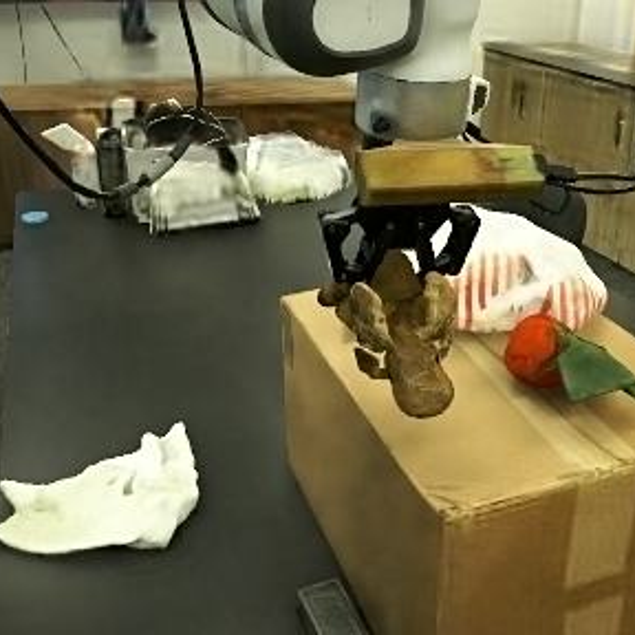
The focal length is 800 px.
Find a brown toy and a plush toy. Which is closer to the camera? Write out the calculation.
Brown toy: pixel (404, 318), depth: about 67.1 cm
Plush toy: pixel (541, 356), depth: about 79.1 cm
Compare the depths: 67.1 < 79.1
Closer to the camera: brown toy
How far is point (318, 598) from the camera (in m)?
0.869
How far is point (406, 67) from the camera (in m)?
0.569
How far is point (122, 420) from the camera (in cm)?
122.6
